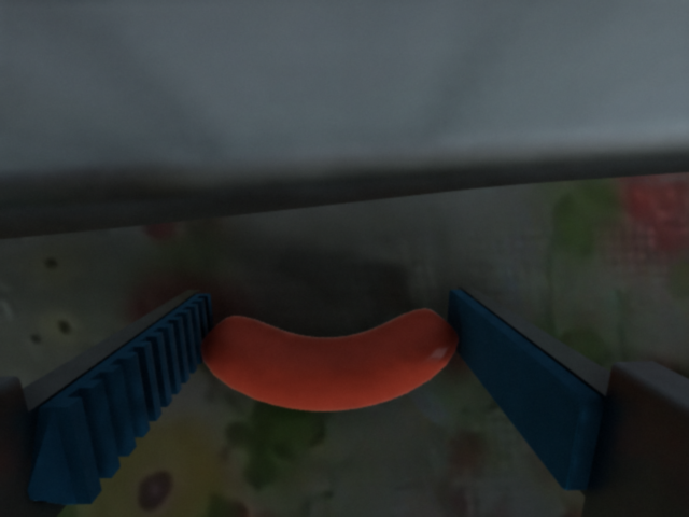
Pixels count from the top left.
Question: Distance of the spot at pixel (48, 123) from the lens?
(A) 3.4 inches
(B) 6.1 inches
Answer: (A) 3.4 inches

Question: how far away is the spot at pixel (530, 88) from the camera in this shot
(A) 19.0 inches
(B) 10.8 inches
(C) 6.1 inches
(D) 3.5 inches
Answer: (D) 3.5 inches

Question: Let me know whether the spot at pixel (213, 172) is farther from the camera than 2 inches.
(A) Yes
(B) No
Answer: (A) Yes

